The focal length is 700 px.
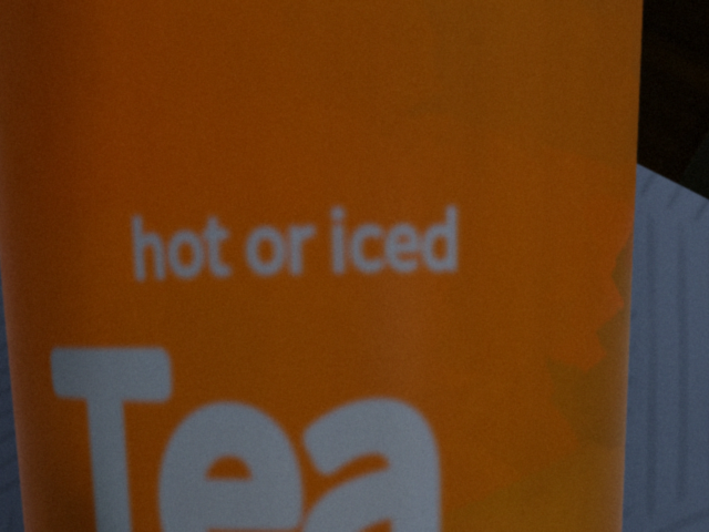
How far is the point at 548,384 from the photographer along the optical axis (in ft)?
0.198

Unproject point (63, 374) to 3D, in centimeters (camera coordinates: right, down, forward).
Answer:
(-2.5, 0.9, 6.1)

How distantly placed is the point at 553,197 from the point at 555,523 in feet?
0.093

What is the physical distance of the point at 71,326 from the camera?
2.35 inches

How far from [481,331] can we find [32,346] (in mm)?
41

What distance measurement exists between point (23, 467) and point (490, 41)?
5.9 cm

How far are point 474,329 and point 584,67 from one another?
0.086 ft

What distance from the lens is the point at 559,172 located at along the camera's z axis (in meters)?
0.061

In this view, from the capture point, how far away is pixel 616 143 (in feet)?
0.222

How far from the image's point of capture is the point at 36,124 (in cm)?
6.1

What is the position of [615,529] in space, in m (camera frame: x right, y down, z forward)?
(0.026, 0.027, 0.071)

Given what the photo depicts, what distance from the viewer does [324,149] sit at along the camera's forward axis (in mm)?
54

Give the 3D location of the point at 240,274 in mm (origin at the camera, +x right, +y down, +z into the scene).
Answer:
(-9, 1, 54)

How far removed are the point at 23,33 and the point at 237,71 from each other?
0.023 m

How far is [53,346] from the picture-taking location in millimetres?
61

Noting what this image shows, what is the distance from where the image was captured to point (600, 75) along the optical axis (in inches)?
2.55

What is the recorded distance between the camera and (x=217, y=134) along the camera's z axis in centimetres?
5.4
